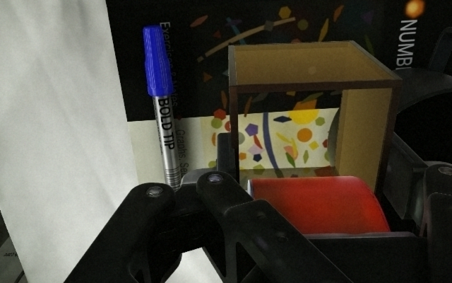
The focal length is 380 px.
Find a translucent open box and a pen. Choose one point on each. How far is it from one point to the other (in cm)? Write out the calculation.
Translucent open box: pixel (371, 146), depth ≈ 15.6 cm
Pen: pixel (157, 73), depth ≈ 28.1 cm
Gap across the image ≈ 12.2 cm
Depth gap = 28.1 - 15.6 = 12.5 cm
Straight-line distance = sqrt(gap across the image^2 + depth gap^2) = sqrt(12.2^2 + 12.5^2) = 17.5 cm
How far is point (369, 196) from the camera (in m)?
0.149
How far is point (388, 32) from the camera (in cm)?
29.0
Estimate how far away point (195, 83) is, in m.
0.304
